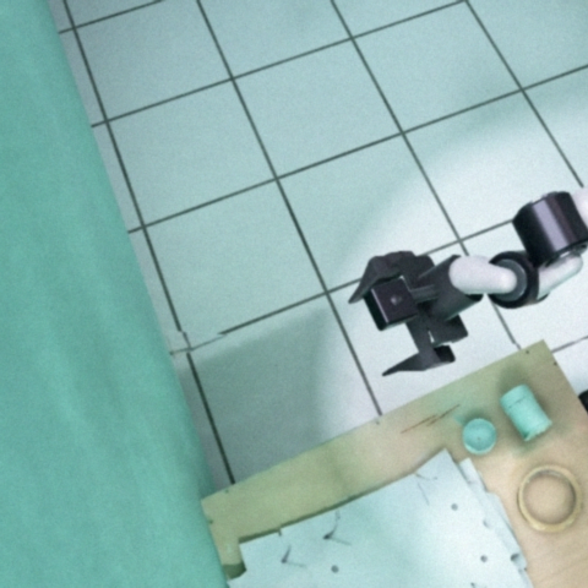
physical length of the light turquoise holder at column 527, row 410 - 8cm.
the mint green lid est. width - 5cm.
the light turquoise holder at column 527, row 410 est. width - 4cm.
